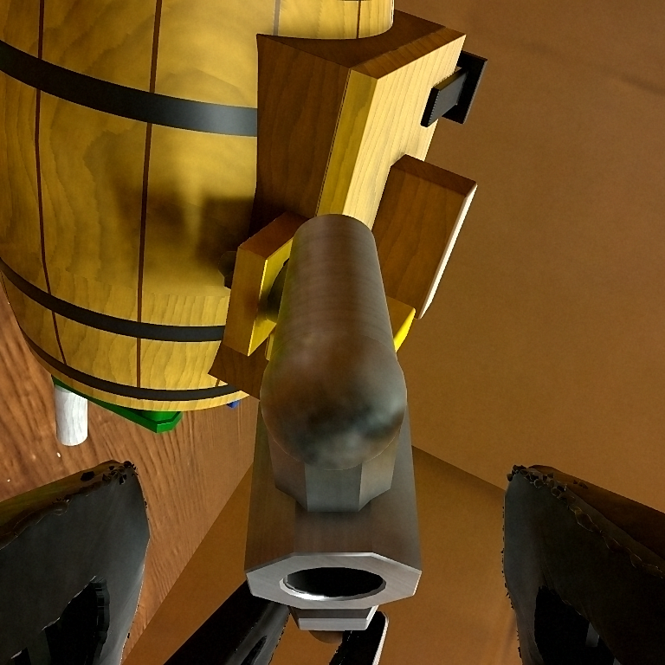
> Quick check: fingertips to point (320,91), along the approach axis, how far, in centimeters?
9.5 cm
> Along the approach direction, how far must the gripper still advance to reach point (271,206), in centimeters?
10.6 cm
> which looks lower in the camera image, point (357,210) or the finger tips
the finger tips
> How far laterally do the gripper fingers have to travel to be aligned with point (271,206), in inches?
left by 0.6 in
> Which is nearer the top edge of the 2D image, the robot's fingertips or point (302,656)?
the robot's fingertips
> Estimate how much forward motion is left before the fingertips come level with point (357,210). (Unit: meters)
0.110 m
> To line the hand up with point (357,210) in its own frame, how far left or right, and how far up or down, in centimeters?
right by 0.8 cm, up by 1.6 cm
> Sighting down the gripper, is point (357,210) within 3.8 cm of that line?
yes
